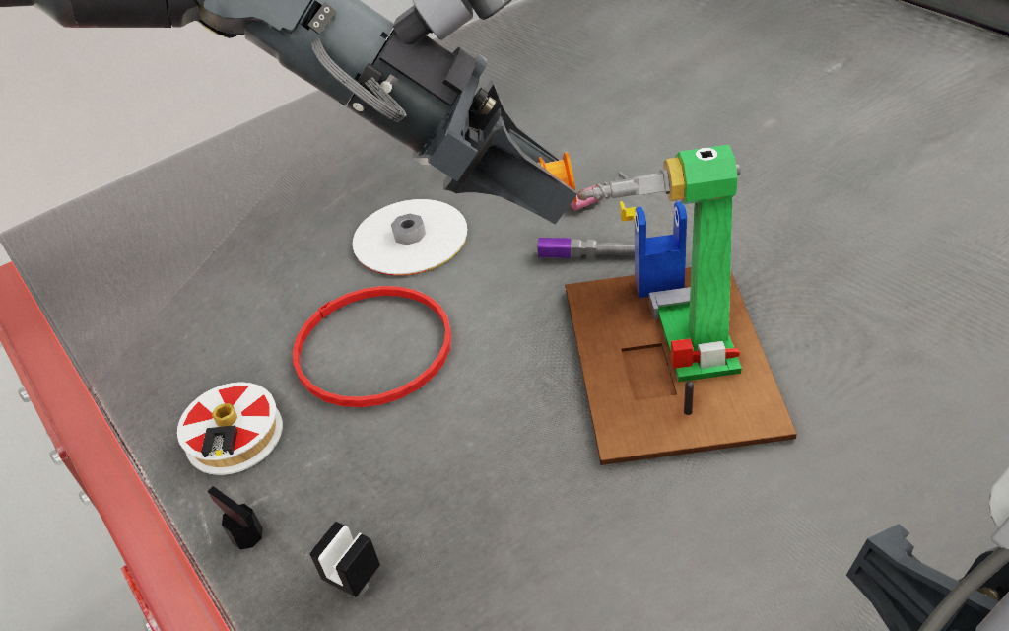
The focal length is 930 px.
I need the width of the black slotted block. Probably around 4.0 cm.
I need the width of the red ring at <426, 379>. Probably around 12.5 cm.
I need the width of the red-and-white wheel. Probably around 6.9 cm.
